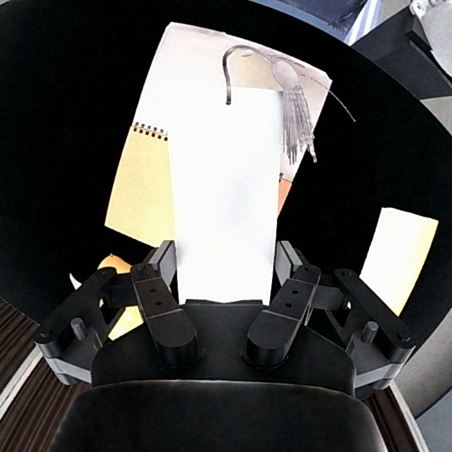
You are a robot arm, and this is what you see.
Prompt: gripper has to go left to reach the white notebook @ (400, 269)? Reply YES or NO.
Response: NO

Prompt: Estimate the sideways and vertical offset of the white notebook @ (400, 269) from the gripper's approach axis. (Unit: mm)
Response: Move 301 mm right and 103 mm down.

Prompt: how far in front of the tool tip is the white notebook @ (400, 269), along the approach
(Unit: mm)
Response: 136 mm more.

